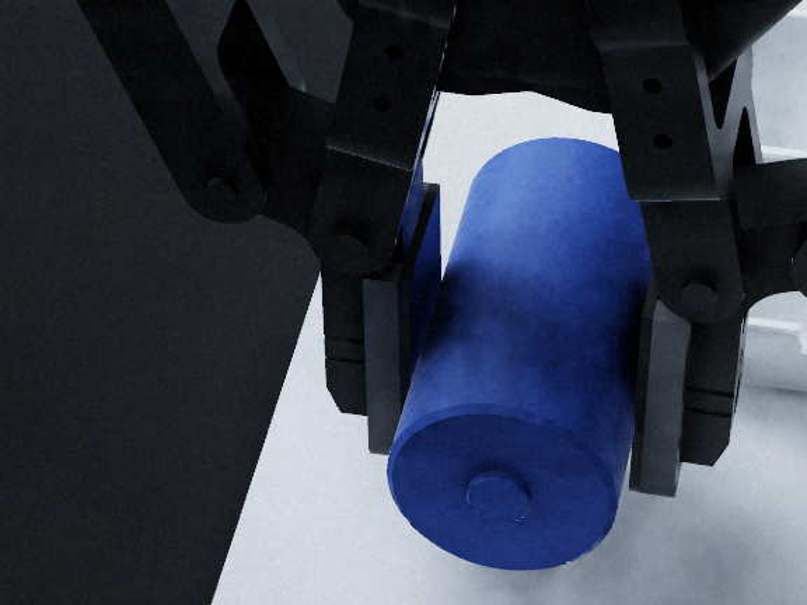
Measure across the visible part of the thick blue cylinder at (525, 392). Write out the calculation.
Real size ~ 6.7 cm
Endpoints: (482, 565), (588, 141)
Apparent size = sqrt((588 - 482)**2 + (565 - 141)**2) = 437 px
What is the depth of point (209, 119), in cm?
43.8
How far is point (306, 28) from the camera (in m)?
0.591
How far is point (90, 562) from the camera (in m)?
0.501
